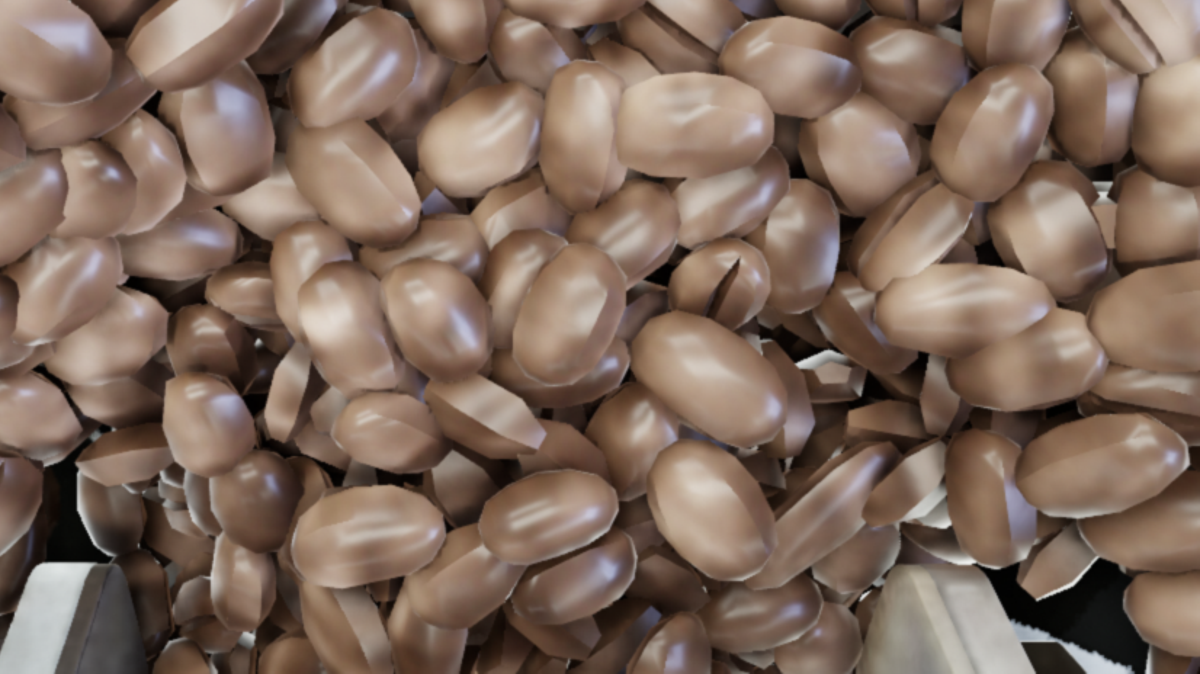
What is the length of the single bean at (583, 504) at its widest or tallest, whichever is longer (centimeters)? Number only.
1.0
